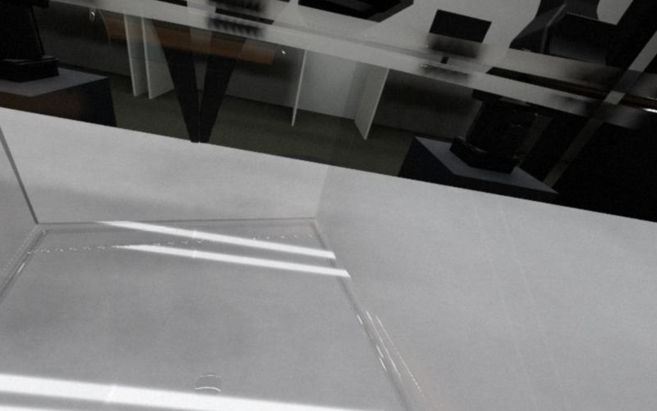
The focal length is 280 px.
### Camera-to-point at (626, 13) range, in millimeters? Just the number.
1190

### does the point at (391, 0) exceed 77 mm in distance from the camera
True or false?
true

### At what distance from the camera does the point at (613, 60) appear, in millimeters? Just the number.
1207

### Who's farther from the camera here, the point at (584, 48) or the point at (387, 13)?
point at (584, 48)

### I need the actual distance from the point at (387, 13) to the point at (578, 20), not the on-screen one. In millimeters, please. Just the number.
279

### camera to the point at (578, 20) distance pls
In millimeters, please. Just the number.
312

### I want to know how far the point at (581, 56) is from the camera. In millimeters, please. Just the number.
322

